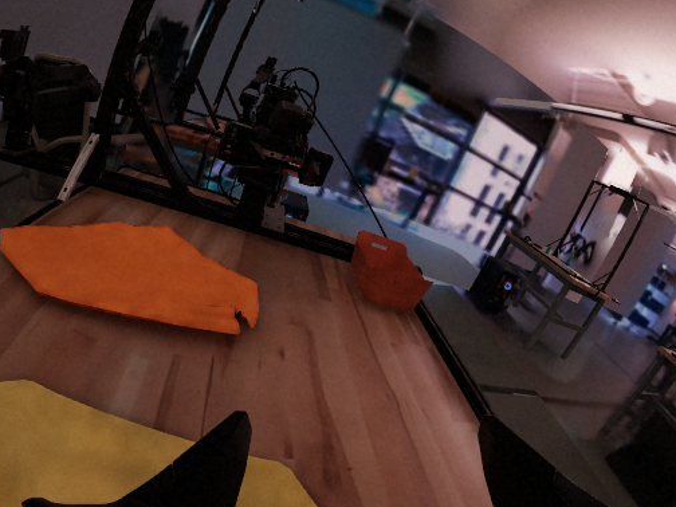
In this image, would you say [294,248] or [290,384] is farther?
[294,248]

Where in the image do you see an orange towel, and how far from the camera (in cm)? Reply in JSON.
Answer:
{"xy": [99, 255], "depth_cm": 42.2}

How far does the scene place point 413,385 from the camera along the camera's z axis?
456 mm

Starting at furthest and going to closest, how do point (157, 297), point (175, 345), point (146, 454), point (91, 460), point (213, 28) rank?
point (213, 28)
point (157, 297)
point (175, 345)
point (146, 454)
point (91, 460)

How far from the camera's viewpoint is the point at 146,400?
276 millimetres

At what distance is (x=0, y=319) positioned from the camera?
0.254m

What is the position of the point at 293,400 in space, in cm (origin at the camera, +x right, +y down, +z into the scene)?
(-5.1, 15.6, 35.4)

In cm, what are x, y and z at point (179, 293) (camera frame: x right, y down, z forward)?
(-20.9, 4.8, 42.9)

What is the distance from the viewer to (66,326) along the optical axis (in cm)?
30.1

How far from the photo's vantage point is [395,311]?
0.650 m

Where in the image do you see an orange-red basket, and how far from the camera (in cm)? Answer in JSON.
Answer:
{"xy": [372, 274], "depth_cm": 61.4}

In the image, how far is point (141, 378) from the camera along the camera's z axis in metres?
0.295

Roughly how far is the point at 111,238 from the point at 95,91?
601 mm

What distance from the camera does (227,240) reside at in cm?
65.0

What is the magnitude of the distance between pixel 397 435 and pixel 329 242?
532 millimetres

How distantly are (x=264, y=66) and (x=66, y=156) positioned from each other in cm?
105.1

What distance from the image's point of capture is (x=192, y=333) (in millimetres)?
387

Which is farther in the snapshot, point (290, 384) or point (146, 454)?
point (290, 384)

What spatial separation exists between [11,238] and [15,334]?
0.657 feet
